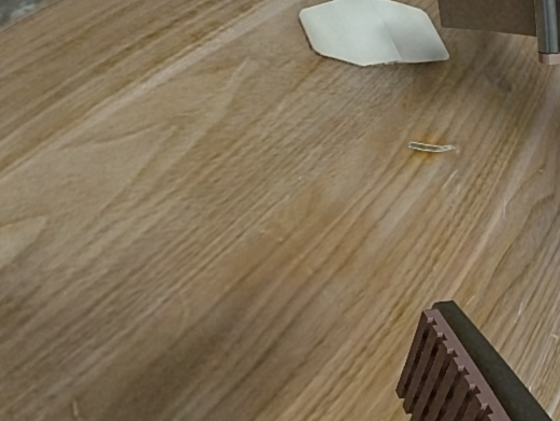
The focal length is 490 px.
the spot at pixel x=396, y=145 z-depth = 26.1 centimeters
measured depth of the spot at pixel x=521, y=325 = 25.7 centimeters
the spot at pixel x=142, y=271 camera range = 18.6 centimeters
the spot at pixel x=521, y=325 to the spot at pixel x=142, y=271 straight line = 21.1 centimeters
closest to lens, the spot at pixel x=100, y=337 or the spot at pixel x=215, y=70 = the spot at pixel x=100, y=337
